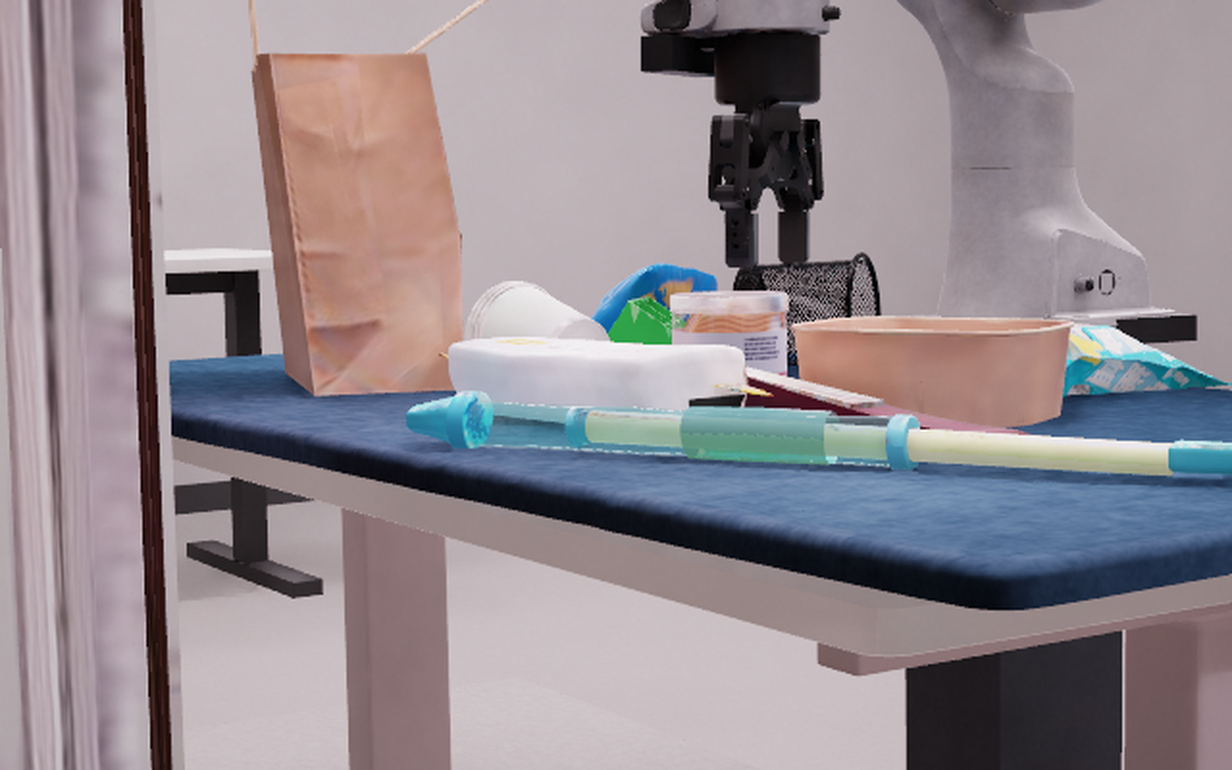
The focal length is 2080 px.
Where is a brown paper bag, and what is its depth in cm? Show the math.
Location: (355, 312)
Opposite edges: (367, 53), (367, 394)
Apparent size = 394 - 53 = 341 px
Physical size: about 24.2 cm
Distance from the camera = focal length * physical size / apparent size = 2080 * 24.2 / 341 = 147.6 cm
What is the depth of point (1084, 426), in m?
1.221
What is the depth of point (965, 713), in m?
1.876
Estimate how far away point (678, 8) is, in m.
1.463
